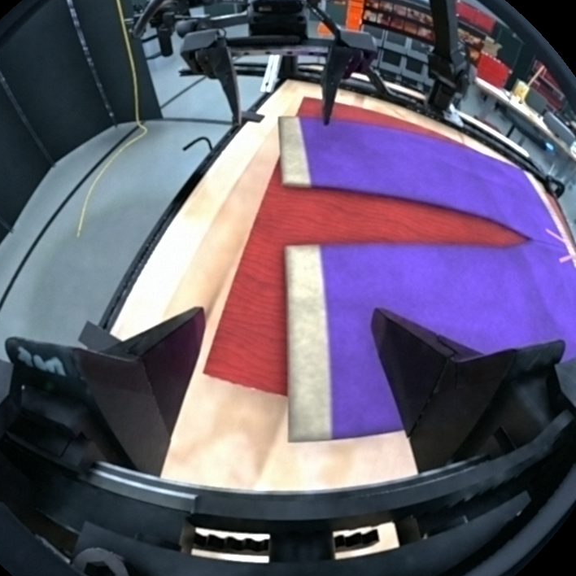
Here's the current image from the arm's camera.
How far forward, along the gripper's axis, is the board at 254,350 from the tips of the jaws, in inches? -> 1.0 inches.
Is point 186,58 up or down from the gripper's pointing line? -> Up.
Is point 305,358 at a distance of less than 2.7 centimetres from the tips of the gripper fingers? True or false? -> False.
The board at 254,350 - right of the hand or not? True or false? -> False.
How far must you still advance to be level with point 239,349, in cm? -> 2.7 centimetres.
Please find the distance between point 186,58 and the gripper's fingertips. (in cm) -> 24.6 centimetres.
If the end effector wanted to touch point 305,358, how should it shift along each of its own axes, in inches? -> Right 0.5 inches; down 1.4 inches; forward 0.8 inches.
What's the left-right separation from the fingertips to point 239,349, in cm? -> Left 2.6 centimetres.
